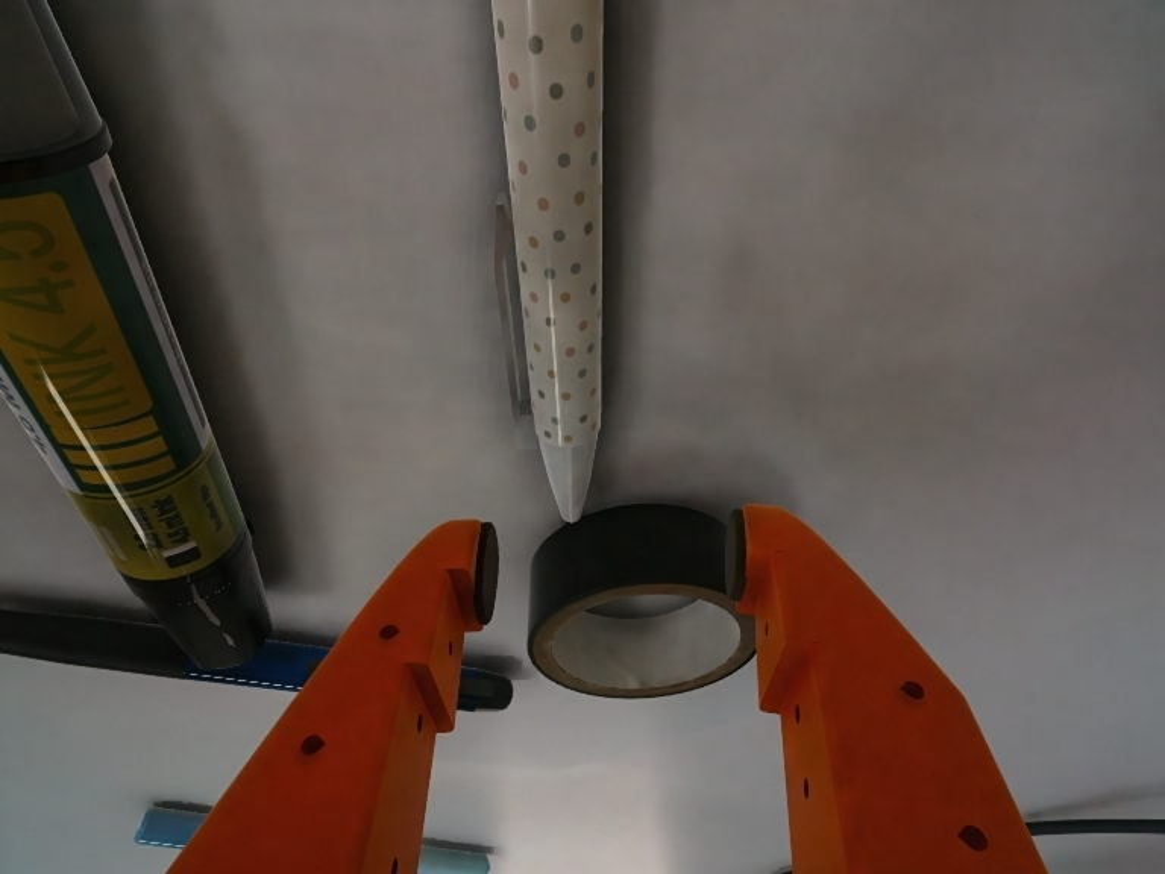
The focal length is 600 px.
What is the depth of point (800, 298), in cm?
8.8
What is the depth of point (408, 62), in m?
0.07
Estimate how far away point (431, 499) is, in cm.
11.5
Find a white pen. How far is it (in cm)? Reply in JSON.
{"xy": [565, 220], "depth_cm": 6.8}
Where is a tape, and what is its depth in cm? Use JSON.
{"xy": [618, 651], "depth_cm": 13.9}
